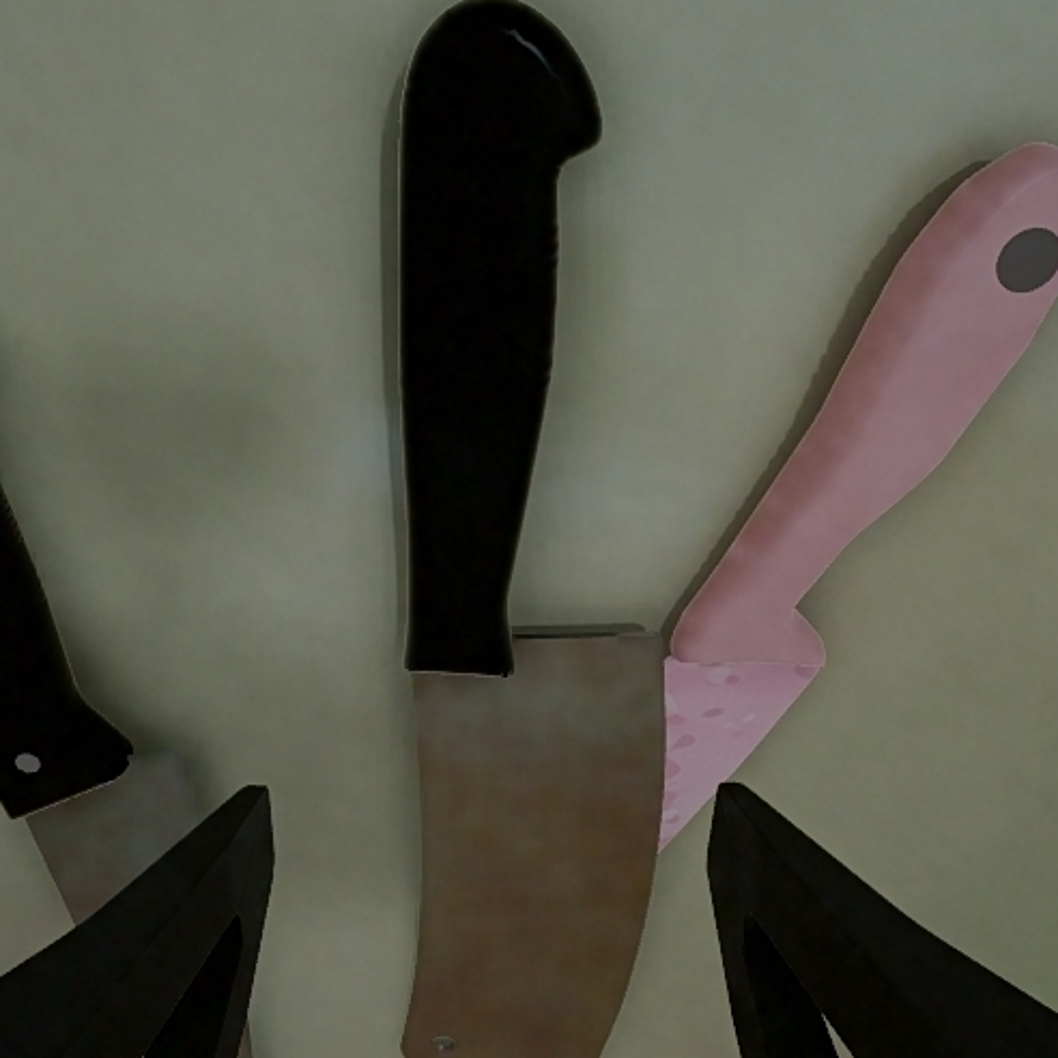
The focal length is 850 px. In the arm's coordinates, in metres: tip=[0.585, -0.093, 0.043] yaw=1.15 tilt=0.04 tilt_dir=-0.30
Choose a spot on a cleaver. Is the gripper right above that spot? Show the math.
Cleaver: pixel (579, 803)
Going straight down, the gripper lands at: (488, 557)
Offset right in the picture: about 0.025 m
Offset up in the picture: about -0.075 m
Picture right, in the arm's axes = (cos(yaw), sin(yaw)) = (cos(1.15), sin(1.15)) = (0.408, 0.913)
Picture up, in the arm's axes = (-sin(yaw), cos(yaw)) = (-0.913, 0.408)
Move = offset right * picture right + offset up * picture up = 0.025 * (0.408, 0.913) + (-0.075) * (-0.913, 0.408) = (0.079, -0.008) m
Target = tip + move = (0.585, -0.093) + (0.079, -0.008) = (0.664, -0.101) m
Length of the move = sqrt(0.079^2 + (-0.008)^2) = 0.079 m
Lined up (within 0.02 m)? 0.079 >= 0.02, so no
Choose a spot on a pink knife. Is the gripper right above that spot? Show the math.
Pink knife: pixel (979, 239)
Going straight down, the gripper lands at: (488, 557)
Offset right in the picture: about 0.082 m
Offset up in the picture: about 0.065 m
Picture right, in the arm's axes = (cos(yaw), sin(yaw)) = (cos(1.15), sin(1.15)) = (0.408, 0.913)
Picture up, in the arm's axes = (-sin(yaw), cos(yaw)) = (-0.913, 0.408)
Move = offset right * picture right + offset up * picture up = 0.082 * (0.408, 0.913) + 0.065 * (-0.913, 0.408) = (-0.026, 0.101) m
Target = tip + move = (0.585, -0.093) + (-0.026, 0.101) = (0.559, 0.008) m
Length of the move = sqrt((-0.026)^2 + 0.101^2) = 0.104 m
Lined up (within 0.02 m)? 0.104 >= 0.02, so no
